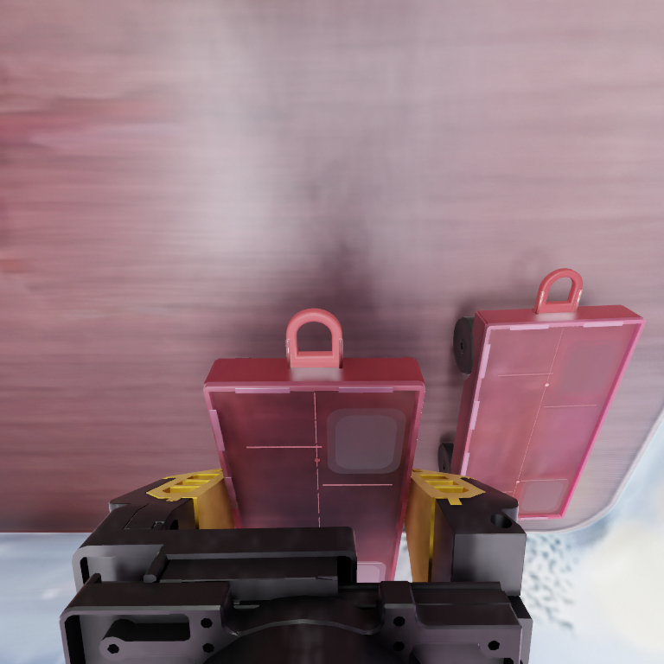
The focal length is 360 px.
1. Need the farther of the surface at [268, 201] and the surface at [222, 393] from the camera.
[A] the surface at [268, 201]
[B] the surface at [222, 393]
[A]
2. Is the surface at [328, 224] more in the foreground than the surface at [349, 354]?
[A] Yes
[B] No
[A]
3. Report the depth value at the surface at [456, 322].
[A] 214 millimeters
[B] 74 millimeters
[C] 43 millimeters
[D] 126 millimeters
[A]
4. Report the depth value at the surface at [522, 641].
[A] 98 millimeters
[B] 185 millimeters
[A]
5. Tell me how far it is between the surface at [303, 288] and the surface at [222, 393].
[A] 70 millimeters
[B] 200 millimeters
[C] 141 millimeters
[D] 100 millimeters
[D]
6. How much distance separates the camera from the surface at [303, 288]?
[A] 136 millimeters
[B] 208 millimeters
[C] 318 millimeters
[B]
